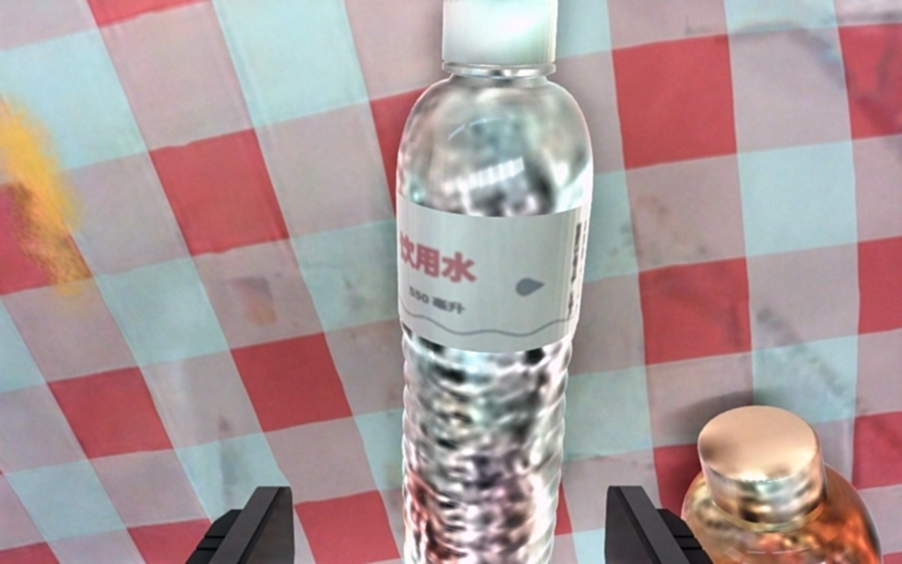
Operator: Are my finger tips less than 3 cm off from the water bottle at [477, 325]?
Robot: No.
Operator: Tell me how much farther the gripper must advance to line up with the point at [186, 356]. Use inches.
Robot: 4.2 in along the approach axis.
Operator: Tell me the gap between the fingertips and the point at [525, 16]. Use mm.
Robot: I'd put it at 122 mm.
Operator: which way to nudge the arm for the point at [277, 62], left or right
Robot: Pretty sure it's left.
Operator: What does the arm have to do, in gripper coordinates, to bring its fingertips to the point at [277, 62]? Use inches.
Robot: Move the gripper 2.2 in to the left, 4.5 in up and 3.0 in forward.
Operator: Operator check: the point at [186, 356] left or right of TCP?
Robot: left
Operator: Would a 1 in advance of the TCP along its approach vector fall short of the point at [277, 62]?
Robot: Yes.
